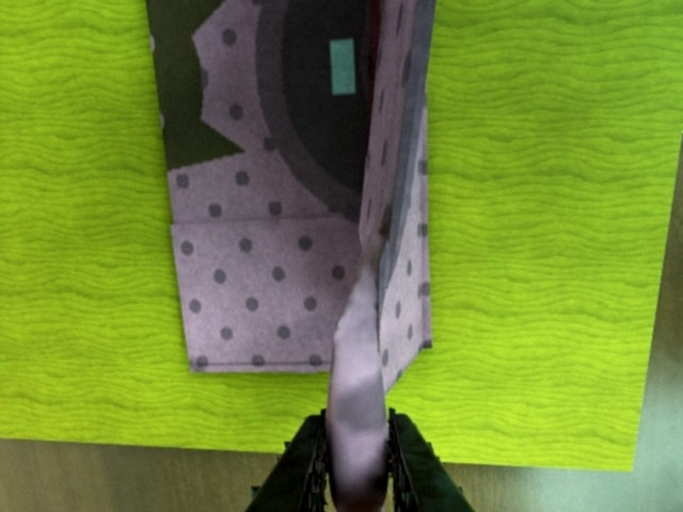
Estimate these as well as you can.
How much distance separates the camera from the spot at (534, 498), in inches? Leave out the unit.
13.6
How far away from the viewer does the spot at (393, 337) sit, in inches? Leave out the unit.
7.5
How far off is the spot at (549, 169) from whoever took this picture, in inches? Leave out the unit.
8.5
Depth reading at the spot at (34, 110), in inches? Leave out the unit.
9.3
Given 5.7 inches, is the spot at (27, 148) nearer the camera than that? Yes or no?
No
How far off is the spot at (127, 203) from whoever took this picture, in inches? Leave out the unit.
9.6
